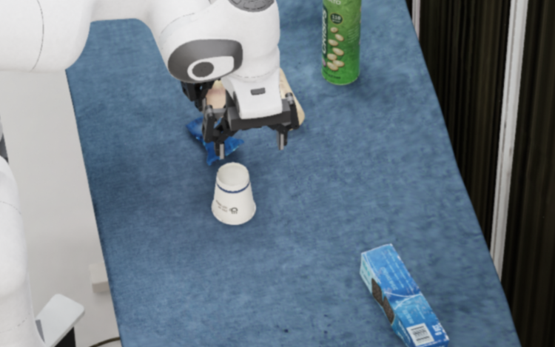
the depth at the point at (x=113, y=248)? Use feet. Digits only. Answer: 14
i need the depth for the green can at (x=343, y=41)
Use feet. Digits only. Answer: 15
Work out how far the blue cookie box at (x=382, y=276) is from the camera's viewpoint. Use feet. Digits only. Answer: 14
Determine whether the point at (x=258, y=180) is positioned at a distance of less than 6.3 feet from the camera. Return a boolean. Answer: false
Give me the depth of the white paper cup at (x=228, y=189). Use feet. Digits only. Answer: 14
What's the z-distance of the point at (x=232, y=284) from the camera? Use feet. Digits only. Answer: 14
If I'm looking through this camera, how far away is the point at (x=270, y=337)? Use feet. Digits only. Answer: 14
